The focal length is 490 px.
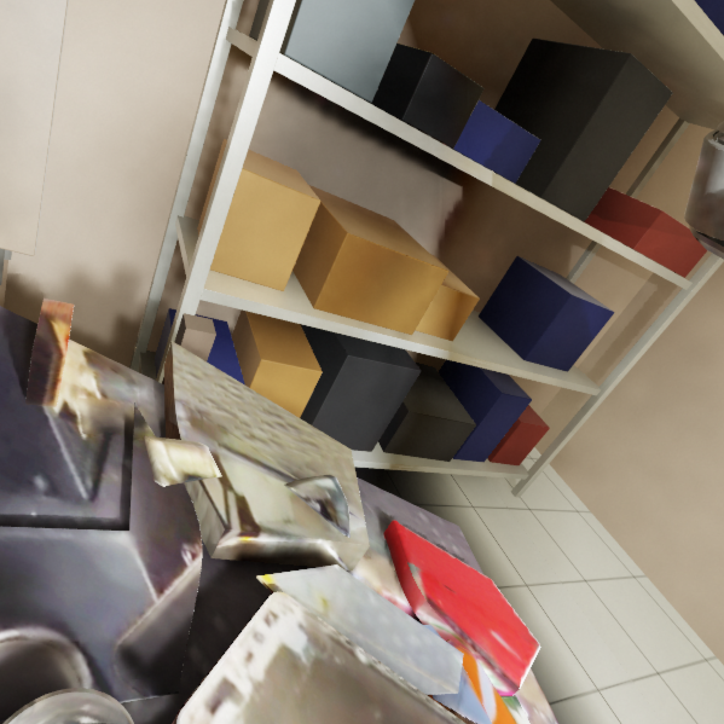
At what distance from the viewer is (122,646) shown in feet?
0.77

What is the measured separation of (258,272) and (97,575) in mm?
884

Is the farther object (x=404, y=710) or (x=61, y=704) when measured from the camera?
(x=404, y=710)

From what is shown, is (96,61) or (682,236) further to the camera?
(682,236)

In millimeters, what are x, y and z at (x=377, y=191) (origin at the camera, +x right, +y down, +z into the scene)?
(43, -481, 1421)

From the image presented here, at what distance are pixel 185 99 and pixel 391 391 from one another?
86.1cm

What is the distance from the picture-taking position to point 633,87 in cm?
108.8

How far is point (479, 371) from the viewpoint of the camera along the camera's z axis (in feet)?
5.50

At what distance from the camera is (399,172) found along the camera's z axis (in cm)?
141.2

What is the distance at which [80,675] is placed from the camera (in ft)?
0.71

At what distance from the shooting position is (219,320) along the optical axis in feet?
4.65

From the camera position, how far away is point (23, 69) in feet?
1.44

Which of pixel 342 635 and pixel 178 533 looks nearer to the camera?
pixel 342 635

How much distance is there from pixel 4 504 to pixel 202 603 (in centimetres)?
13.2

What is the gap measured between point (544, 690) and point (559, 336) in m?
0.99

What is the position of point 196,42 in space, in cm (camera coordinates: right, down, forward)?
(-35.5, -67.7, 108.2)

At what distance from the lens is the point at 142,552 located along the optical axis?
28.2 centimetres
